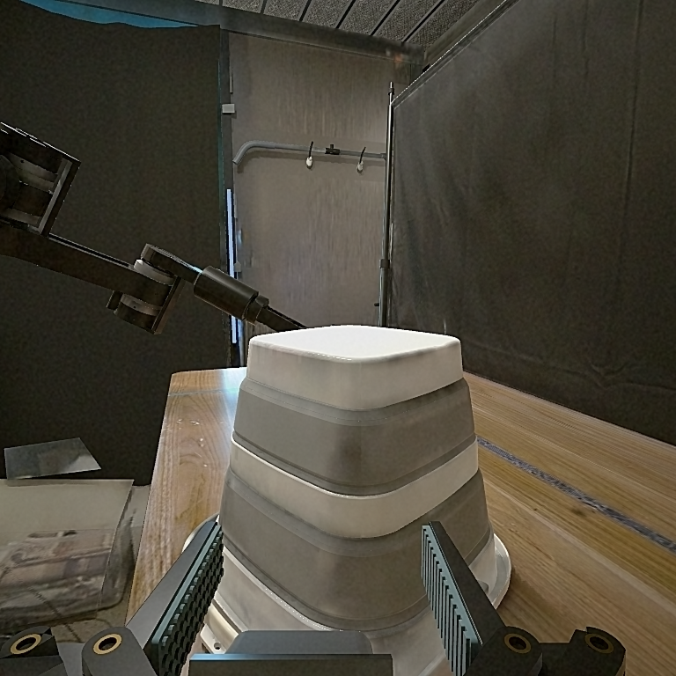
Q: Is the spot at x=506, y=546 more than 10 inches from where the picture was taken? Return a boolean.
A: true
Q: Is the spot at x=128, y=269 more than 60 inches from where the picture was taken? Return a boolean.
A: false
Q: Is the spot at x=619, y=158 more than 60 inches from where the picture was taken? Return a boolean.
A: false
Q: Is the spot at x=246, y=519 more than 30 inches from where the picture was taken? Return a boolean.
A: false
